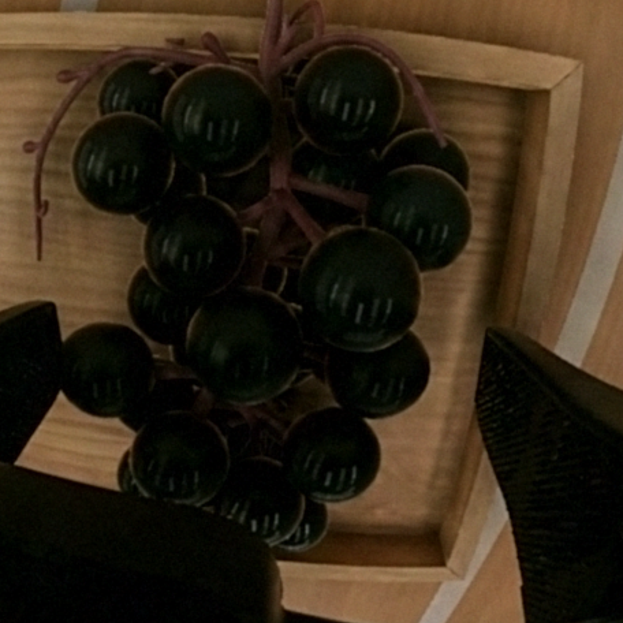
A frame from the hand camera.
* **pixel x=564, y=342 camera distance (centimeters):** 15.8
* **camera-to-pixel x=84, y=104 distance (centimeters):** 12.5
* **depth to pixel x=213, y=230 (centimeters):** 9.9
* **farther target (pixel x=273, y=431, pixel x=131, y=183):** pixel x=273, y=431
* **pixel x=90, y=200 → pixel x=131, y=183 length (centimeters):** 1.0
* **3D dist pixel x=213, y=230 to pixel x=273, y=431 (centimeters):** 5.4
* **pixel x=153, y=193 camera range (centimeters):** 10.0
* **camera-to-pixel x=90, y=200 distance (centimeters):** 9.7
